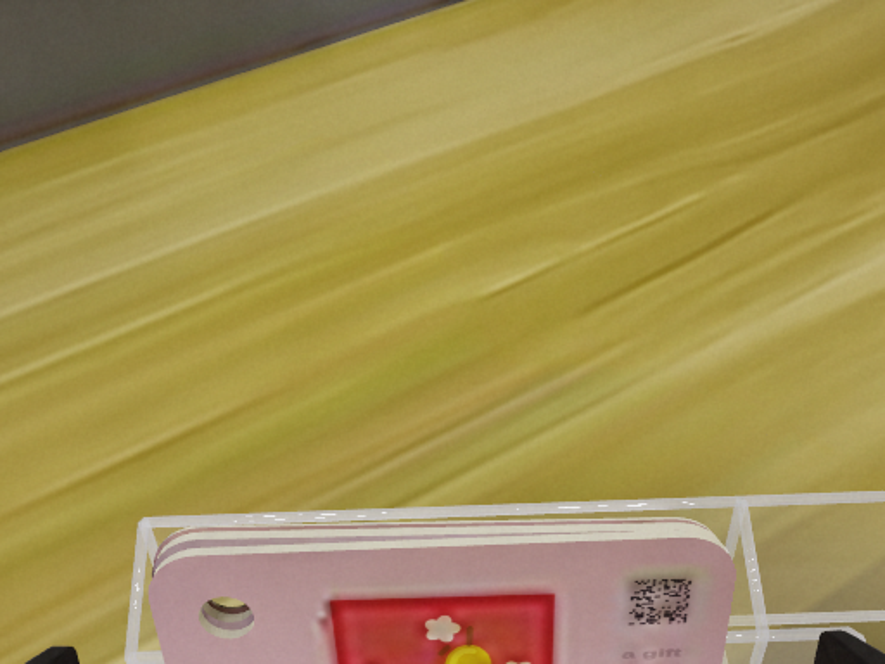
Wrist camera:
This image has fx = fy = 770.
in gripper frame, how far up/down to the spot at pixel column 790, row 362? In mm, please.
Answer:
23 mm down
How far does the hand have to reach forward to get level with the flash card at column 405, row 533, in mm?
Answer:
7 mm
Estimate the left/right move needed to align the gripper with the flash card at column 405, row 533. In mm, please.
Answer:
6 mm left
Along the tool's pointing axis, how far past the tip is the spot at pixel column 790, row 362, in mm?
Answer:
152 mm
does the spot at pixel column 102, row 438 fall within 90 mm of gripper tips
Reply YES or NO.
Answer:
NO
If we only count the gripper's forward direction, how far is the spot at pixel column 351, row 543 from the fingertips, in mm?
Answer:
5 mm
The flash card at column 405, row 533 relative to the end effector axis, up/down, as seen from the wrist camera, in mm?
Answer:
18 mm up
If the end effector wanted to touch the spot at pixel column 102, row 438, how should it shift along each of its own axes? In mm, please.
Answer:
107 mm left, then 41 mm down, then 134 mm forward
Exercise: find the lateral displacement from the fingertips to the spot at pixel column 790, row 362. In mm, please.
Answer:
115 mm right
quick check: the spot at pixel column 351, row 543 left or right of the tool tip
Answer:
left
